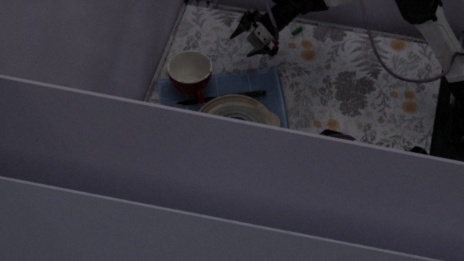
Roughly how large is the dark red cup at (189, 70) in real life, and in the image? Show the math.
True size ≈ 11.8 cm
Edge pixels: (182, 95), (195, 50)
Apparent size = √((195 − 182)² + (95 − 50)²) = 47 px
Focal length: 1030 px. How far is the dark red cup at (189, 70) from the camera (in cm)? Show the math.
Distance = focal length × true size ÷ apparent size = 1030 × 11.8 ÷ 47 = 258.6 cm
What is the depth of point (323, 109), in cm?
255.9
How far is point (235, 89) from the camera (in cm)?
260.0
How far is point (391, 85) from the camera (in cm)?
261.0
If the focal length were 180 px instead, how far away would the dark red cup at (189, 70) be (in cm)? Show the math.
Distance = focal length × true size ÷ apparent size = 180 × 11.8 ÷ 47 = 45.2 cm
